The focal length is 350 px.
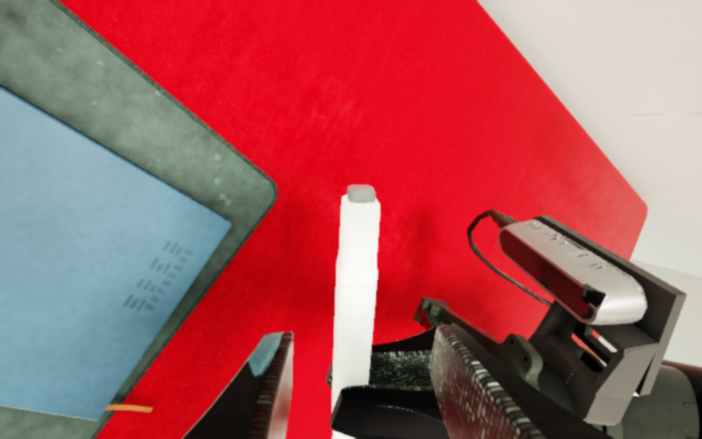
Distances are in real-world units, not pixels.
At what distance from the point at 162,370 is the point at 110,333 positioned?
6.3 cm

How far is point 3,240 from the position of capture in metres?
0.183

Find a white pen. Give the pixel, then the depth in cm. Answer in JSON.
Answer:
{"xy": [357, 325], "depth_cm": 14.4}

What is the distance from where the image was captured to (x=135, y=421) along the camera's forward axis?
262 millimetres

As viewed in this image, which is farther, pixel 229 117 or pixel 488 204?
pixel 488 204

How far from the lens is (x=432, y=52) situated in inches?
13.31

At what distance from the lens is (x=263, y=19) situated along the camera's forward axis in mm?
248

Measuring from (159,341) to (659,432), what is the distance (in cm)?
31.5

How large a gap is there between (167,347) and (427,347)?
0.198m

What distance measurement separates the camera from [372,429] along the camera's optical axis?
0.158 meters

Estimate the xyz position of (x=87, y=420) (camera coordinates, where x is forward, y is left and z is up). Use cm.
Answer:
(24.2, 18.4, -14.0)

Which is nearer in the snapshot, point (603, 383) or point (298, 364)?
point (603, 383)

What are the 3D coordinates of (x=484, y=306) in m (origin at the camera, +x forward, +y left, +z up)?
(0.488, -0.187, -0.123)

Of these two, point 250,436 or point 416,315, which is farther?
point 416,315

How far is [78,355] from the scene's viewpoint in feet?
0.699

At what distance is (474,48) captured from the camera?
367mm

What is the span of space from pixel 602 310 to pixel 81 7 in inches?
12.24

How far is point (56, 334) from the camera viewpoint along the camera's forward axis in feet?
0.671
